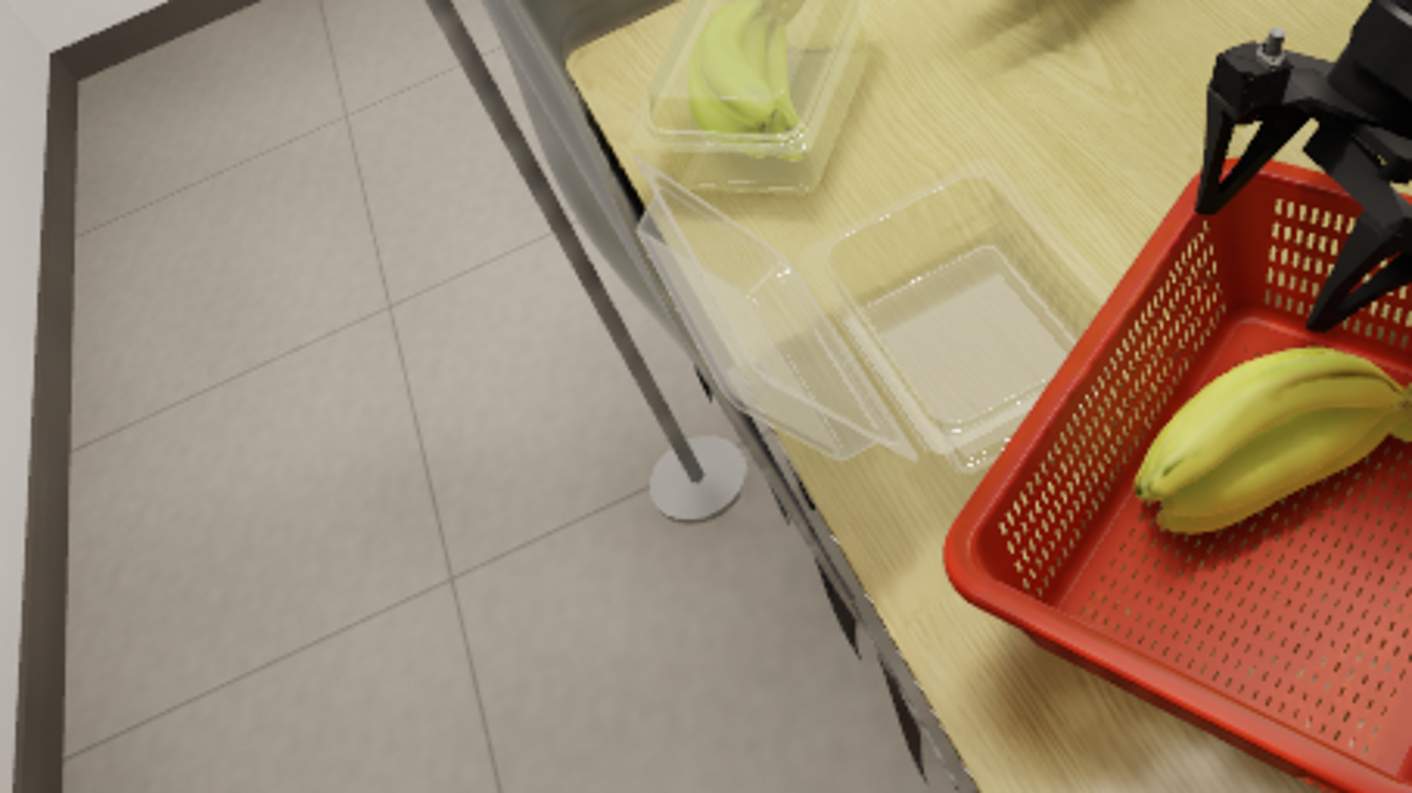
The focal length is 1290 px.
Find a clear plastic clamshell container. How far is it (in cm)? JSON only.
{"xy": [723, 88], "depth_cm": 97.4}
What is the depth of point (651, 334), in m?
2.014
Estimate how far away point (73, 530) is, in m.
2.063
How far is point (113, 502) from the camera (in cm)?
208.0
